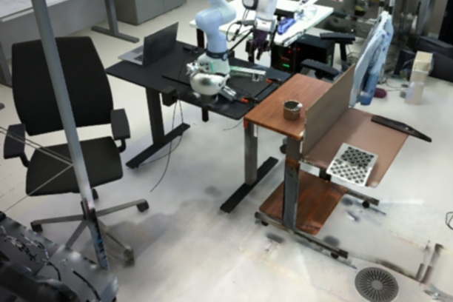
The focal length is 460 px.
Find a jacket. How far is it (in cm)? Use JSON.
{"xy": [359, 75], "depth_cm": 301.9}
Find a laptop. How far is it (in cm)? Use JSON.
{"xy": [164, 38], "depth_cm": 294.9}
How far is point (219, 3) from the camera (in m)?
2.529
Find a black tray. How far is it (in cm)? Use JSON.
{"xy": [414, 133], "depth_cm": 257.0}
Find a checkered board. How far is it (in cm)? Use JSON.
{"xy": [349, 158], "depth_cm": 232.0}
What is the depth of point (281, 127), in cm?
236.7
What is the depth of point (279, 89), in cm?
268.9
